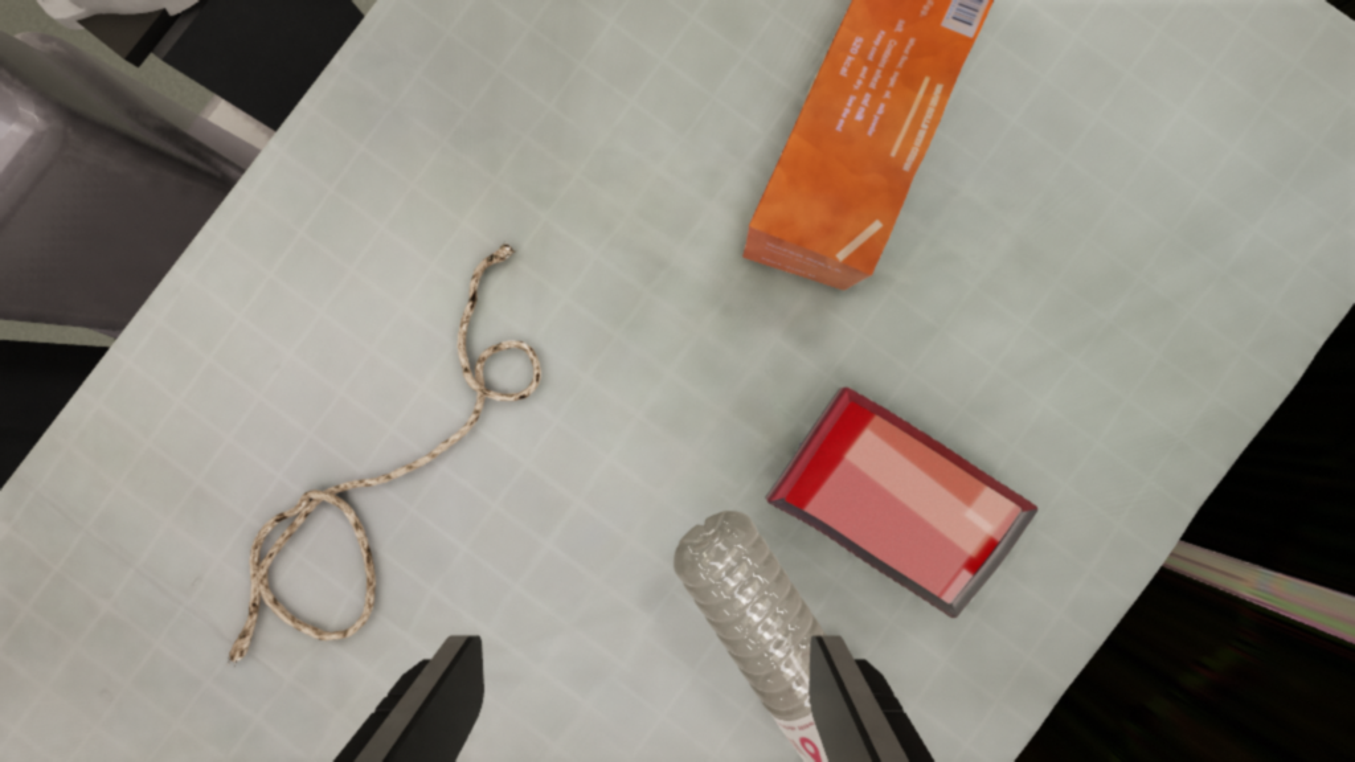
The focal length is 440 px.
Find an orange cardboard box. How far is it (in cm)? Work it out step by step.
Location: (838, 229)
Opposite edges: (804, 100), (924, 153)
Span in the image = √((924 − 804)² + (153 − 100)²) = 131 px
Physical span ≈ 8.1 cm
Depth = focal length × physical span / span in the image = 440 × 8.1 / 131 = 27.2 cm
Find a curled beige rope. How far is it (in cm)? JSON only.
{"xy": [330, 496], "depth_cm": 31.4}
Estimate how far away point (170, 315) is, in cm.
32.8
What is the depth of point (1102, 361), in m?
0.321
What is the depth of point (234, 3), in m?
0.345
